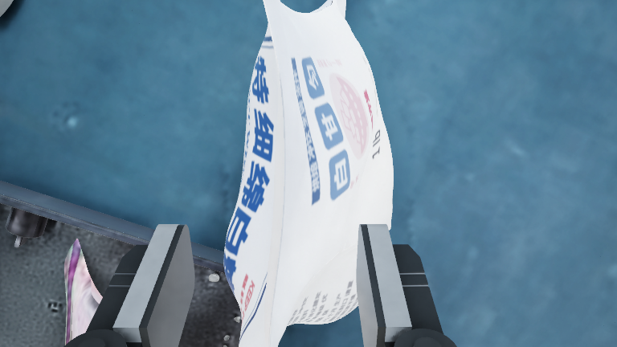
If the gripper were to line up with the white sugar bag at (341, 182), would it shift left or right?
[A] left
[B] right
B

If the gripper were to line up with the point at (346, 48), would it shift left or right?
[A] left
[B] right
B

If the gripper were to line up with the point at (74, 60), would it shift left or right?
[A] left
[B] right
A

